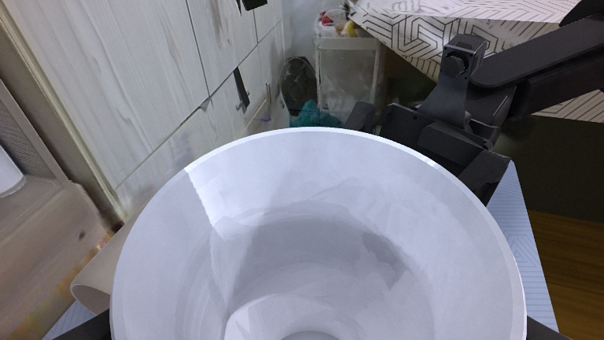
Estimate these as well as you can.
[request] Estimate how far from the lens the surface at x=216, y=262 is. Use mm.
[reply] 114 mm or so.
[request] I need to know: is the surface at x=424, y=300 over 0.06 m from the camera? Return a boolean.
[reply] true
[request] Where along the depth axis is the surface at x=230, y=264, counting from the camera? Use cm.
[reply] 12.1 cm from the camera.
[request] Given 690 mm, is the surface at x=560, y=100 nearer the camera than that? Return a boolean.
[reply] true
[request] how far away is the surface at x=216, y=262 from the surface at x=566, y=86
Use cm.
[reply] Around 41.9 cm.
